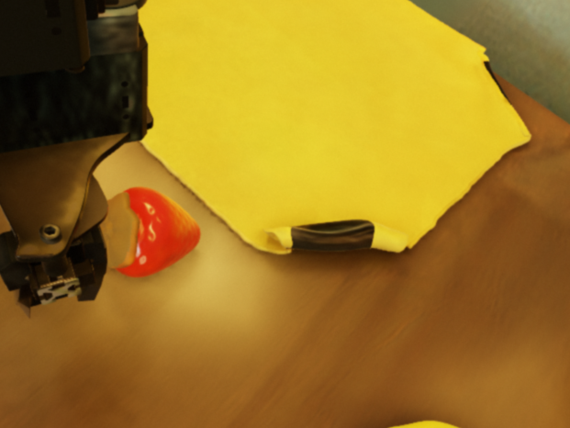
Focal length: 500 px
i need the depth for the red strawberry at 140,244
21.6 centimeters

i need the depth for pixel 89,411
20.6 centimeters

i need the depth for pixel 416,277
27.9 centimeters

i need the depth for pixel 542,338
27.4 centimeters

